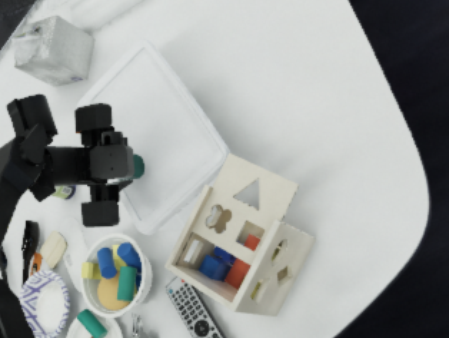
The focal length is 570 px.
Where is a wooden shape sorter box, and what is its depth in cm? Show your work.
Position in the image: (236, 222)
Endpoints: (216, 300), (278, 176)
Size in pixels = sqrt((278 - 216)**2 + (300 - 176)**2) = 139 px
Real size ~ 19.5 cm
Distance = focal length * real size / size in pixels = 570 * 19.5 / 139 = 80.0 cm
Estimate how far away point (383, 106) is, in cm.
87.4
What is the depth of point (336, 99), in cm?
92.3
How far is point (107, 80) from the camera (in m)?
1.052
